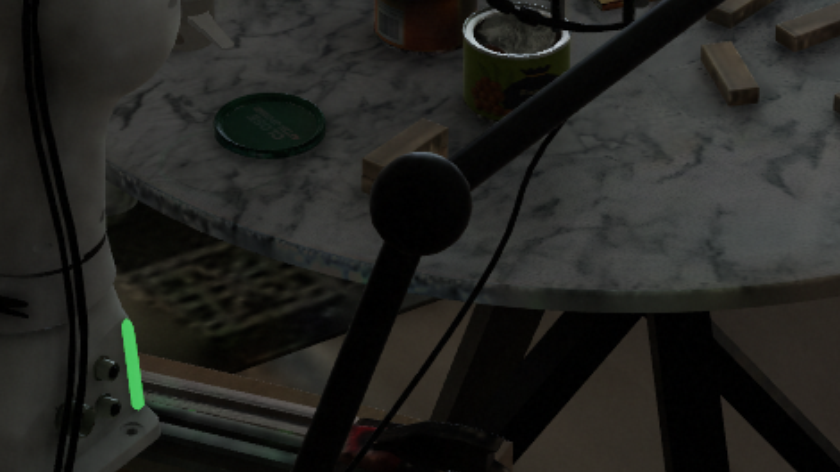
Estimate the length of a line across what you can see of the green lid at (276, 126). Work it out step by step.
Actual size: about 8.8 cm
Opposite edges: (213, 126), (327, 126)
Apparent size = 327 - 213 = 114 px
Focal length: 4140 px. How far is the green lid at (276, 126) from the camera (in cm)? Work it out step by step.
Depth = focal length * actual size / apparent size = 4140 * 8.8 / 114 = 319.6 cm
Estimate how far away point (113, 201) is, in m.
4.464
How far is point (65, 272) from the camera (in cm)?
268.2
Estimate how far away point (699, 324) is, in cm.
361.1
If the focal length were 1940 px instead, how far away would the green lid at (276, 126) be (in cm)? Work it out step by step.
Depth = focal length * actual size / apparent size = 1940 * 8.8 / 114 = 149.8 cm
